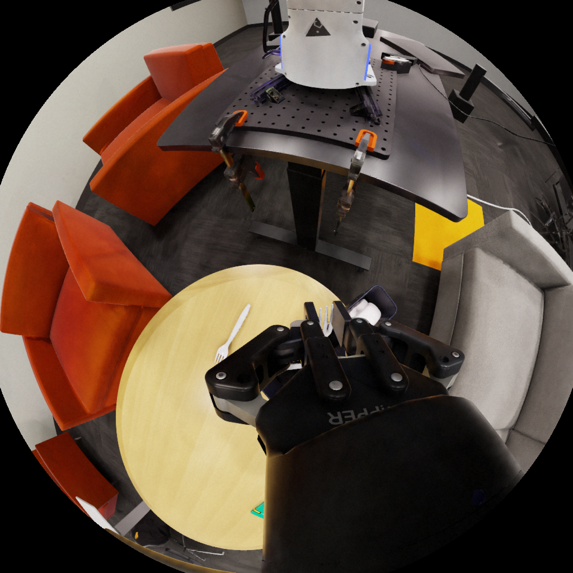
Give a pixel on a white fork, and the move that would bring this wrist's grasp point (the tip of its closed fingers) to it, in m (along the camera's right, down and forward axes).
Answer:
[224,352], offset (-0.163, 0.122, 0.253)

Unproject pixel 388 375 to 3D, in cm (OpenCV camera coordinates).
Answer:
(4.0, 3.5, 7.1)

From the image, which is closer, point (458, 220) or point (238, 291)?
point (458, 220)

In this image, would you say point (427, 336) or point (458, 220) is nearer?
point (427, 336)

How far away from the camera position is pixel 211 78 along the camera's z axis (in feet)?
1.66

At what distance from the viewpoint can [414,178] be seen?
0.24m

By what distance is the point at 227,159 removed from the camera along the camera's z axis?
297 mm

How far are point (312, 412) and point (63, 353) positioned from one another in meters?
1.35

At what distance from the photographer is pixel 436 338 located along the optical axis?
2.257ft

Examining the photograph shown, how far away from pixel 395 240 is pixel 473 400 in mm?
846

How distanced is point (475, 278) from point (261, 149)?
2.568 ft

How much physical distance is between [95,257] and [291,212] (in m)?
0.94

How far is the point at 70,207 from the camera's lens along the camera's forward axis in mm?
617

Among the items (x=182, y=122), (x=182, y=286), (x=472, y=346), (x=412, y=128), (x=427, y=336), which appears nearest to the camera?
(x=427, y=336)

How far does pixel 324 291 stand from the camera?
0.44m

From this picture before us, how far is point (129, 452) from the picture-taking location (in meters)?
0.42

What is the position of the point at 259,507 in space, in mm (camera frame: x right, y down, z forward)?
(-78, 633, 356)

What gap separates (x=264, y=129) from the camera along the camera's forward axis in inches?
10.69
